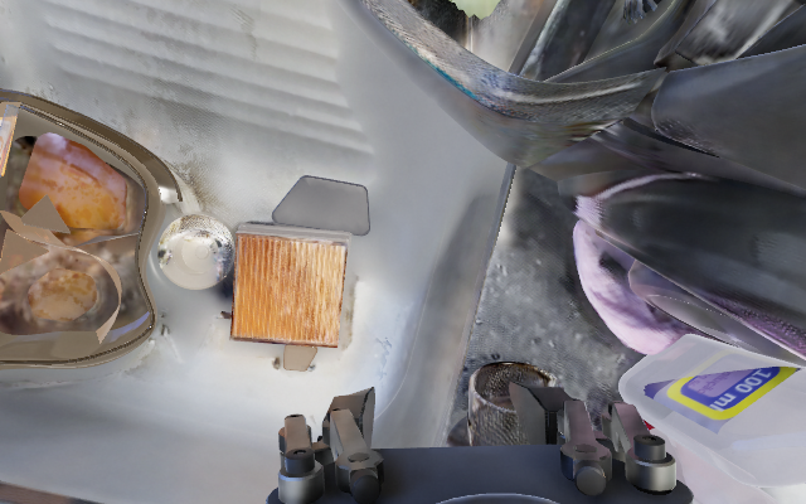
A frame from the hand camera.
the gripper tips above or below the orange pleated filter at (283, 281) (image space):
Below
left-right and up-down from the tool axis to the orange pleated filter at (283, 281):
Left 13.2 cm; up 2.9 cm
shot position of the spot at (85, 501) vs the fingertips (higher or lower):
Lower
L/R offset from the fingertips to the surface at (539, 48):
Right 5.5 cm
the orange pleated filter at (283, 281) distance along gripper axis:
25.2 cm
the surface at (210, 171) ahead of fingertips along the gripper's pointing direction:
30.6 cm
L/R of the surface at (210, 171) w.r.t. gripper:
Left
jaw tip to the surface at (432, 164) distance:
29.4 cm
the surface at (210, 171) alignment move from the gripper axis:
Left 22.1 cm; up 14.0 cm
